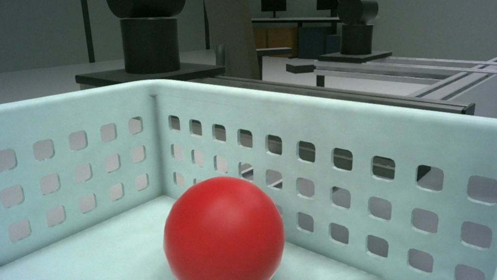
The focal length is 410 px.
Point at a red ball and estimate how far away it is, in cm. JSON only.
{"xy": [209, 243], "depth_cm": 12.8}
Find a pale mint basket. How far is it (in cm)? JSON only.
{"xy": [369, 132], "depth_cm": 14.7}
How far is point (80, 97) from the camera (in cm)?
18.8
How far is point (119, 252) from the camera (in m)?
0.181
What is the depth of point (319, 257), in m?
0.173
